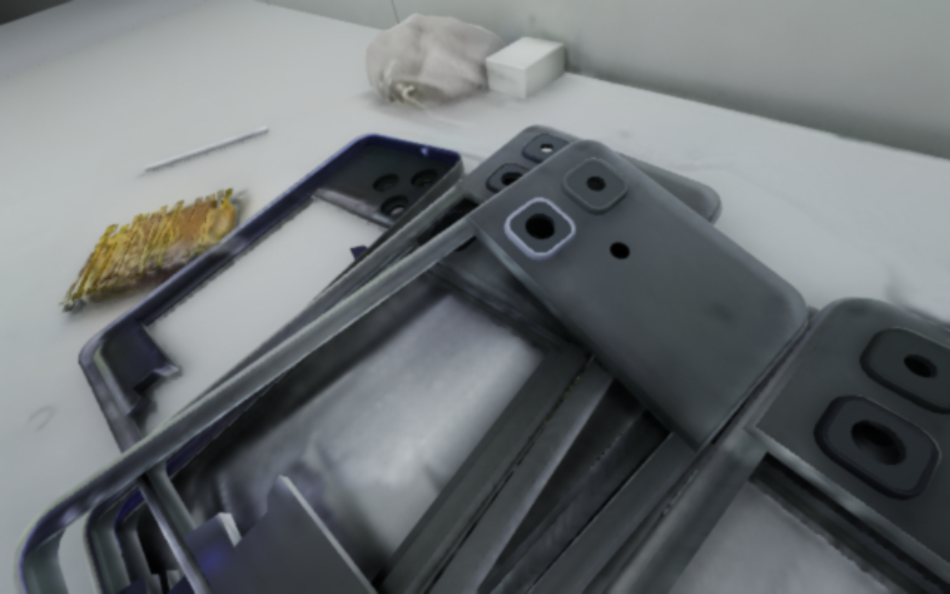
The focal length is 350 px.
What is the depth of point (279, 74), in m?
0.347
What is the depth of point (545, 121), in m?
0.207
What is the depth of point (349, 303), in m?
0.092
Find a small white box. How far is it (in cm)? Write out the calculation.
Pixel: (521, 72)
Endpoints: (486, 67), (563, 67)
Size in pixels = 563 - 486 = 77 px
Physical size: about 5.0 cm
Distance = focal length * physical size / size in pixels = 350 * 5.0 / 77 = 22.7 cm
